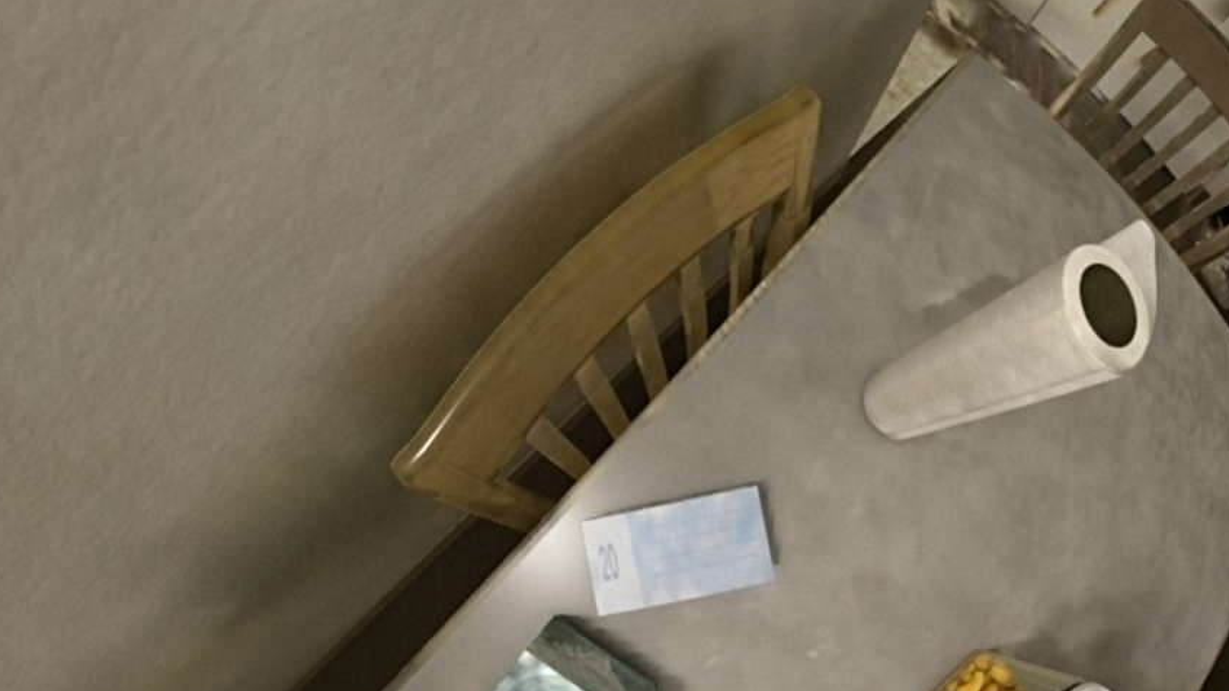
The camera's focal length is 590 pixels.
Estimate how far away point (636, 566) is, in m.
0.402
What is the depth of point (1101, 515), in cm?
45.7
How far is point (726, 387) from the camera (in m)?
0.497
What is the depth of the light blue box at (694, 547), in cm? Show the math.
Physical size ≈ 12.6 cm
Endpoints: (589, 568), (766, 533)
Apparent size = √((766 − 589)² + (568 − 533)²) = 180 px
Distance from the camera = focal length × physical size / apparent size = 590 × 12.6 / 180 = 41.3 cm
